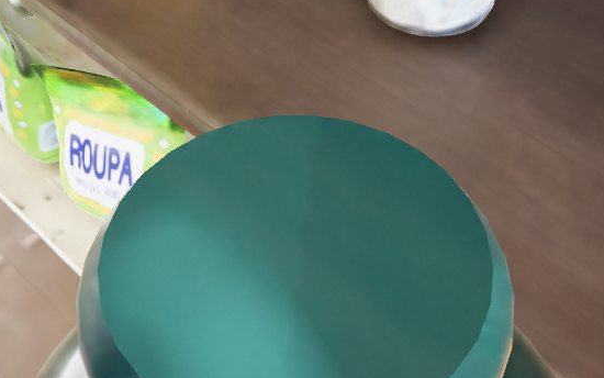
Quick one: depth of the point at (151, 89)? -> approximately 0.335 metres
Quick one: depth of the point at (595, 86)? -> approximately 0.332 metres
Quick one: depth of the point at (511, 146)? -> approximately 0.310 metres
